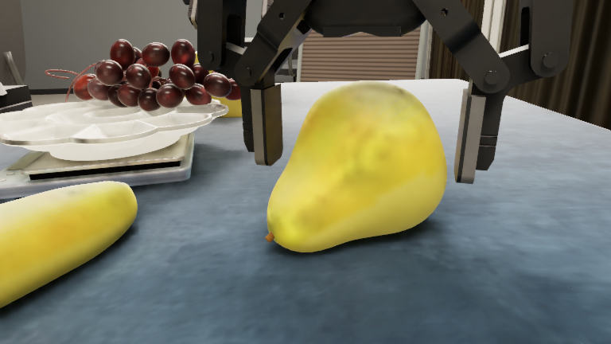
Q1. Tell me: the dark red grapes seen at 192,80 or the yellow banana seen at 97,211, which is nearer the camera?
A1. The yellow banana

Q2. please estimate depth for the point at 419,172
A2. Approx. 159 millimeters

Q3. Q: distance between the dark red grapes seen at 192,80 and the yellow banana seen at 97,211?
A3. Approx. 152 millimeters

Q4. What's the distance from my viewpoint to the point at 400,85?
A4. Approx. 662 millimeters

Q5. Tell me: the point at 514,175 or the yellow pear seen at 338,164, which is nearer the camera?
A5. The yellow pear seen at 338,164

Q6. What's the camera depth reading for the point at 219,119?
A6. Approx. 448 millimeters

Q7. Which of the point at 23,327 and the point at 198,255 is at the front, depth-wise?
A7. The point at 23,327

